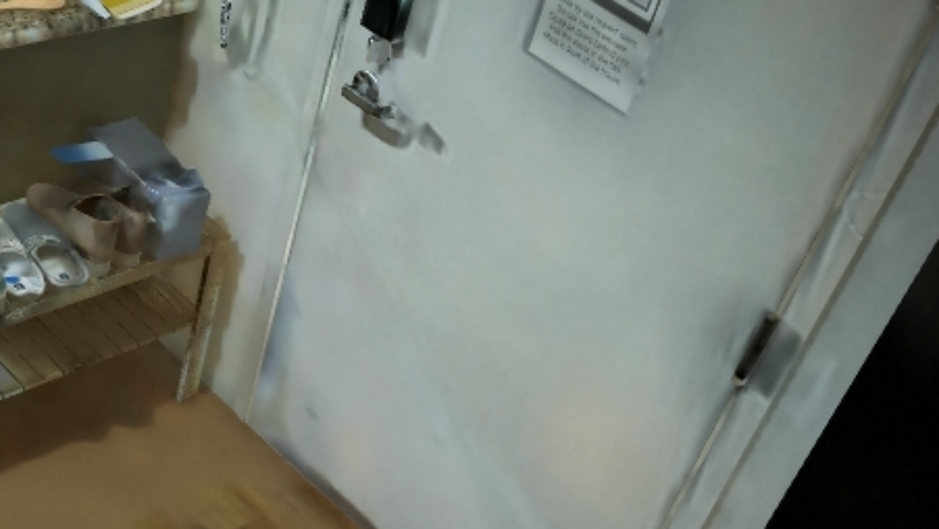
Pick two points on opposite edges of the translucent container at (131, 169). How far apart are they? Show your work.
True span ~ 30.6 cm
Edge pixels: (93, 127), (199, 243)
Apparent span = sqrt((199 - 93)**2 + (243 - 127)**2) = 157 px
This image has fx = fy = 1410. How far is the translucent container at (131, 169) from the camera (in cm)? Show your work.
Depth = focal length * true span / apparent span = 1410 * 30.6 / 157 = 274.8 cm
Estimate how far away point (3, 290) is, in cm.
247.7
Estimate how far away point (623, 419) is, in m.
2.320
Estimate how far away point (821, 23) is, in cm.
185.9
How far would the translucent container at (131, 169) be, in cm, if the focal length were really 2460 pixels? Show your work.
Depth = focal length * true span / apparent span = 2460 * 30.6 / 157 = 479.5 cm
